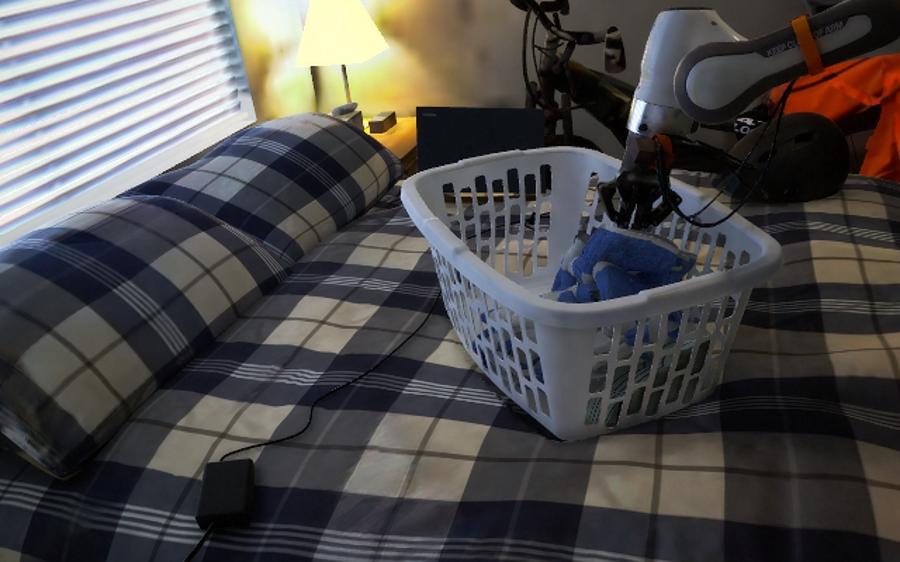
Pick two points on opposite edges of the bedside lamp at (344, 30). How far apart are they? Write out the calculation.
Actual size ≈ 25.8 cm
Opposite edges: (321, 65), (362, 5)
Size in the image = √((362 - 321)² + (65 - 5)²) = 73 px
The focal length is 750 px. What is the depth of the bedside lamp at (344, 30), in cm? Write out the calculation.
Depth = focal length × actual size / size in the image = 750 × 25.8 / 73 = 265.1 cm
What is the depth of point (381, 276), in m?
1.539
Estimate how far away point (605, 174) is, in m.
1.367
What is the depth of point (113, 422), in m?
1.151
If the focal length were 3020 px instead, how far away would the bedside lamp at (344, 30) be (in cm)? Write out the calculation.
Depth = focal length × actual size / size in the image = 3020 × 25.8 / 73 = 1067.3 cm
